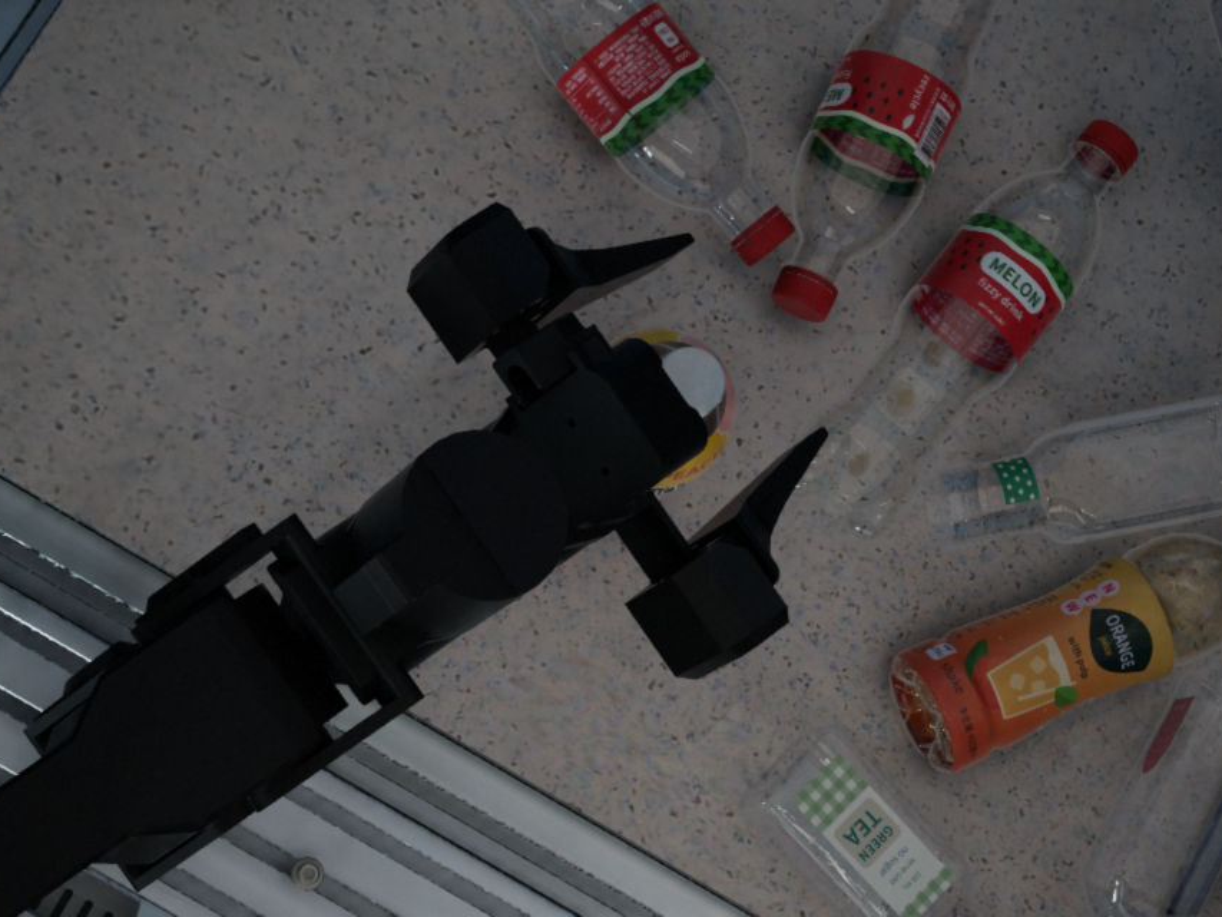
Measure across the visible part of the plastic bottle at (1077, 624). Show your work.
True span ≈ 5.5 cm
Opposite edges: (1060, 587), (1108, 693)
Span in pixels = √((1108 - 1060)² + (693 - 587)²) = 116 px
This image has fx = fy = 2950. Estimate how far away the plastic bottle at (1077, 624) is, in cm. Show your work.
Distance from the camera = focal length · true span / span in pixels = 2950 · 5.5 / 116 = 139.9 cm
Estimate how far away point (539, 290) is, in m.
1.065
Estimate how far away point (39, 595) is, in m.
1.346
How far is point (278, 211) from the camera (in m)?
1.383
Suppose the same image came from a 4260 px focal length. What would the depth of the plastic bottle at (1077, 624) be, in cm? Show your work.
Distance from the camera = focal length · true span / span in pixels = 4260 · 5.5 / 116 = 202.0 cm
